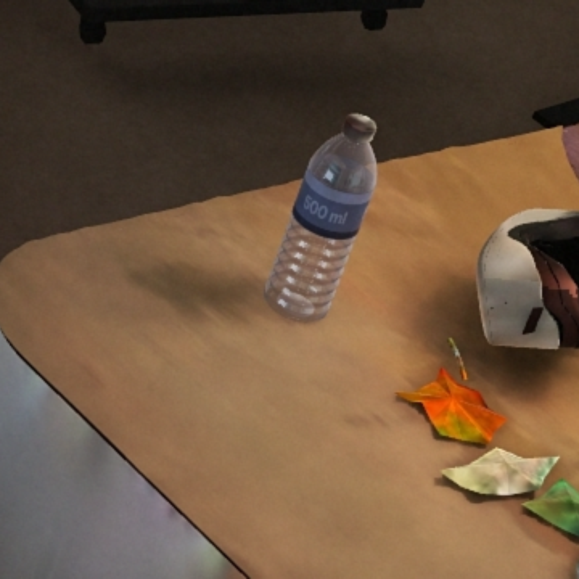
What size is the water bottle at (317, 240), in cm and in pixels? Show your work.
Real span ≈ 20.1 cm
Opposite edges: (289, 319), (363, 115)
Span in pixels = √((363 − 289)² + (319 − 115)²) = 217 px
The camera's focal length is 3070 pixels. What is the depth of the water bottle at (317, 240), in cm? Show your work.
Depth = focal length × real span ÷ span in pixels = 3070 × 20.1 ÷ 217 = 284.4 cm
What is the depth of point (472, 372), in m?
2.776
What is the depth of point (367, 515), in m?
2.542
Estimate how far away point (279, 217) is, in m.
2.887
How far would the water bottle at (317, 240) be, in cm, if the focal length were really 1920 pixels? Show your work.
Depth = focal length × real span ÷ span in pixels = 1920 × 20.1 ÷ 217 = 177.8 cm
